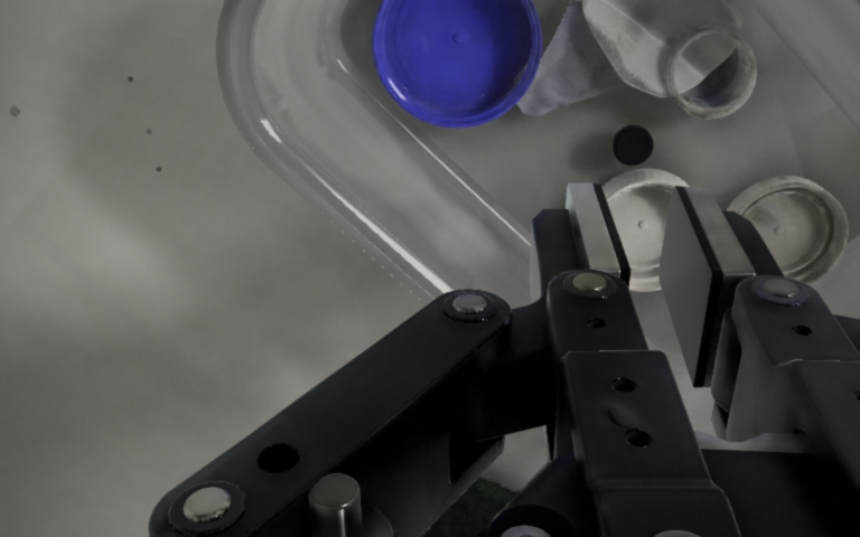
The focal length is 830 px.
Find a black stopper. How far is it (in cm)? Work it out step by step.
Position in the image: (641, 143)
Edge pixels: (611, 145), (653, 145)
Size in pixels = 653 - 611 = 42 px
Physical size: about 1.0 cm
Depth = focal length * physical size / size in pixels = 830 * 1.0 / 42 = 19.8 cm
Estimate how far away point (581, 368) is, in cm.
9.6
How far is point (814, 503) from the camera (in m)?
0.09
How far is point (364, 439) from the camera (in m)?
0.09
